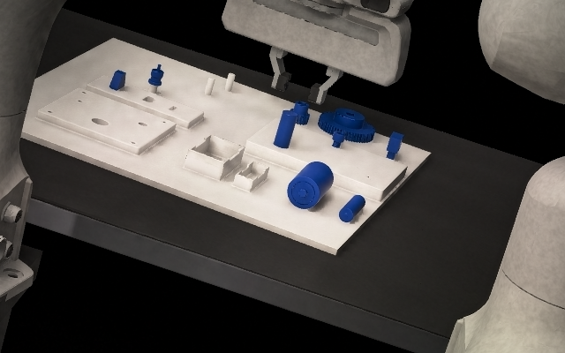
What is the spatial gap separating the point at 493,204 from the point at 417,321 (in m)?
0.392

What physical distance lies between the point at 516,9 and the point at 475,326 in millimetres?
260

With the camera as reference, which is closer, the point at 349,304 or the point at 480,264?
the point at 349,304

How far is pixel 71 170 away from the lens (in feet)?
6.956

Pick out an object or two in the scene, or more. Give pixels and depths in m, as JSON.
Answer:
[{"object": "blue peg", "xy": [282, 137], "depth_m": 2.284}, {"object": "large blue round gear", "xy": [365, 132], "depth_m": 2.422}, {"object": "thin blue cylinder", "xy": [353, 211], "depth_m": 2.173}, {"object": "small blue block", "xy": [116, 84], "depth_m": 2.330}, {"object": "large blue cylinder", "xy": [309, 193], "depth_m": 2.169}]

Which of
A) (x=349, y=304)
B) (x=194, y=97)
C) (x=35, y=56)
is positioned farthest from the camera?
(x=194, y=97)

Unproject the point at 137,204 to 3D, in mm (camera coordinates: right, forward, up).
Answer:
(-135, 2085, -26)

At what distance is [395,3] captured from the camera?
2.323m

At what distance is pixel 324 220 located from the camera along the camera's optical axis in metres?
2.164

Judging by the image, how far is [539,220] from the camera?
66.03 inches

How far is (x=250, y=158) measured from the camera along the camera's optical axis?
2273mm

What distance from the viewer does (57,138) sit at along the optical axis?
85.59 inches

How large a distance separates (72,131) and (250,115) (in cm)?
26.6

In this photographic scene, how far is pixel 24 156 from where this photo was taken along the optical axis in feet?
6.957

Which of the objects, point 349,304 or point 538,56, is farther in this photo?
point 349,304

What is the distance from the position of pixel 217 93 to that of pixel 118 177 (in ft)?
1.080

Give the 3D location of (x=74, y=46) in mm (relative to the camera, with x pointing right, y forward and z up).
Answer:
(-230, 2482, 144)

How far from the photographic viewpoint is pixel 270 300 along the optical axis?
2.015 metres
